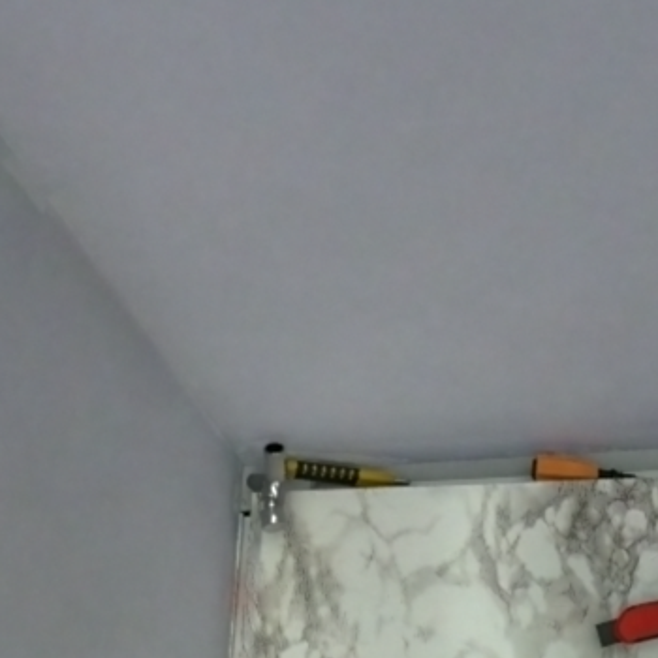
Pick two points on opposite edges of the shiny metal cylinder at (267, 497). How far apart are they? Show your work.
Actual span: about 8.7 cm
Edges: (267, 443), (267, 533)
Apparent span = 533 - 443 = 90 px
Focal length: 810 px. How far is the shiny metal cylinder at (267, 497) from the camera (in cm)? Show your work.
Distance = focal length * actual span / apparent span = 810 * 8.7 / 90 = 78.3 cm
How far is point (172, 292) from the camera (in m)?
0.561
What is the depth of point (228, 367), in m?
0.659
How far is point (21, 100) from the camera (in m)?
0.407
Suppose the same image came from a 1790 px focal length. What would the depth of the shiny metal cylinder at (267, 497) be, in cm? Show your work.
Distance = focal length * actual span / apparent span = 1790 * 8.7 / 90 = 173.0 cm
